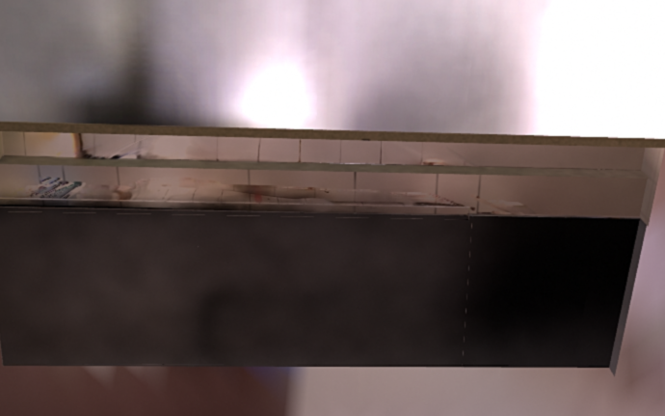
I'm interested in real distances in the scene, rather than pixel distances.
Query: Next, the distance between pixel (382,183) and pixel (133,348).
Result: 1.17 metres
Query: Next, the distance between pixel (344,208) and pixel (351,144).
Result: 0.24 metres
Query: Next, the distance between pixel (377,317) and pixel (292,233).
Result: 0.50 metres
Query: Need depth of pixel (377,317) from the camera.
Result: 3.42 metres
